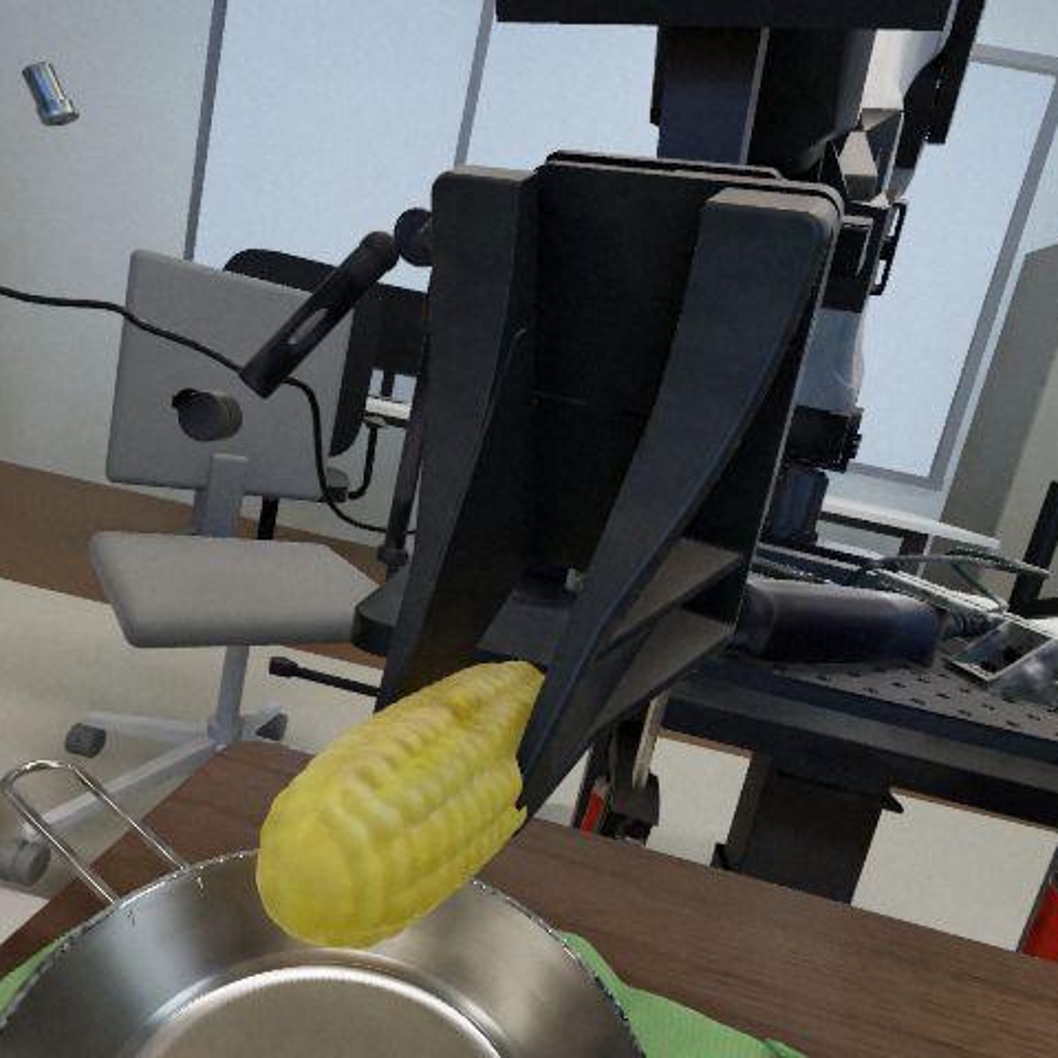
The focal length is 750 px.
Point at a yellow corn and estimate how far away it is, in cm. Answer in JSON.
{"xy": [331, 825], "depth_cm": 10.5}
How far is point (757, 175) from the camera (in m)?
0.15
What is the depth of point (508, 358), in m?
0.16
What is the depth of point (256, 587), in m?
1.23
